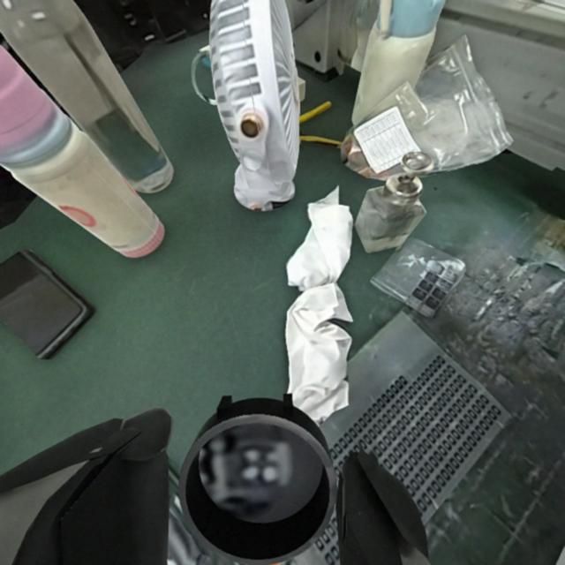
How far away from the viewer does the pink capped flask seen at (98,198) sit? [millimeters] Number only.
220
Determine whether the labelled plastic bag seen at (470,118) is positioned at a distance of less than 100 mm from the camera.
No
The spot at pixel (451,278) is how far from the camera? [millimeters] Number only.
270
Between the labelled plastic bag seen at (470,118) and the pink capped flask seen at (98,198), how far is it? [millimeters] Number only.
435
which is nearer, the white cloth seen at (322,317) or the spot at pixel (139,248)
white cloth seen at (322,317)
Need depth of the black phone seen at (41,305) from the camera. [millimeters] Number only.
278
